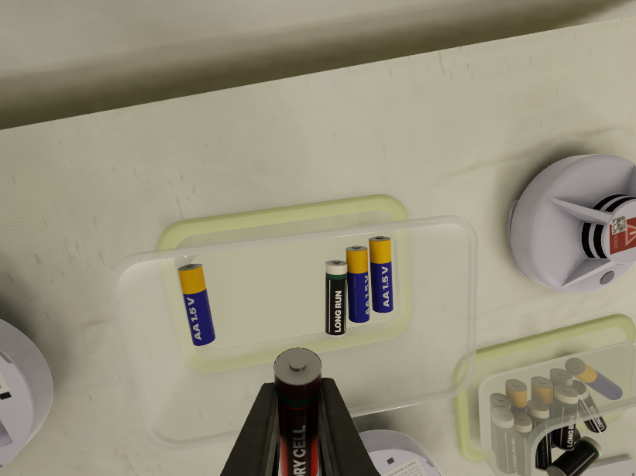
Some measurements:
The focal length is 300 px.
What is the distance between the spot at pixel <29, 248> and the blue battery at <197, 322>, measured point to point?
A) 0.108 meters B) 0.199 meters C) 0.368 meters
A)
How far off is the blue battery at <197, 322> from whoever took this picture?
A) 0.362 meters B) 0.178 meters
B)
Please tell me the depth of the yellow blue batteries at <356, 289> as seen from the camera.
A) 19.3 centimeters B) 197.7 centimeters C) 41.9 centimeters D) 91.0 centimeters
A)
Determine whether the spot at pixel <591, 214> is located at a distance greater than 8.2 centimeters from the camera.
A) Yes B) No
A)
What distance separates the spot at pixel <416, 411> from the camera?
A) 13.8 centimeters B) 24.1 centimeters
B)
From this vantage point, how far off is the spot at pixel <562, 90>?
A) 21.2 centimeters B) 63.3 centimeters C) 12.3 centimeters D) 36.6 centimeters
A)
